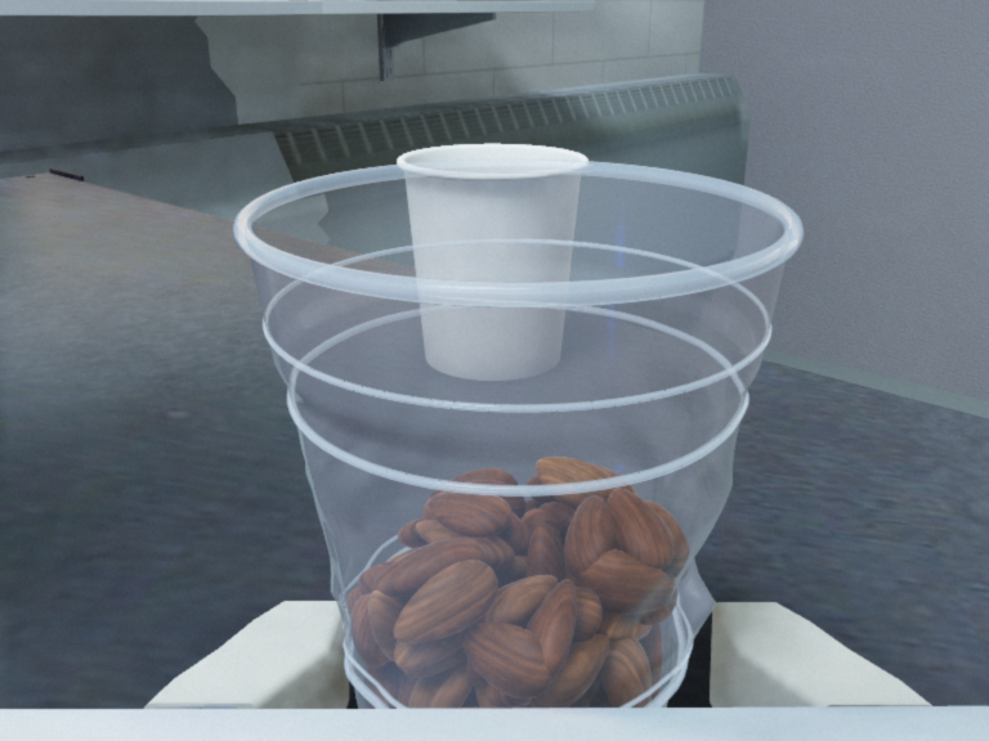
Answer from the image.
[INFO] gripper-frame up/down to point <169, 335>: Up by 44 millimetres
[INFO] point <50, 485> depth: 309 millimetres
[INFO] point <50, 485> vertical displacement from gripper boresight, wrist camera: Up by 6 millimetres
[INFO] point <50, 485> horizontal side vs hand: Left
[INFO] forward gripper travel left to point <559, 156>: 240 millimetres
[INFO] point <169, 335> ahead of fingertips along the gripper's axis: 266 millimetres
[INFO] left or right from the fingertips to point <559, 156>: Right
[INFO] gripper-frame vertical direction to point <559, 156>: Up
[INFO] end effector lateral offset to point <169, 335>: Left by 170 millimetres
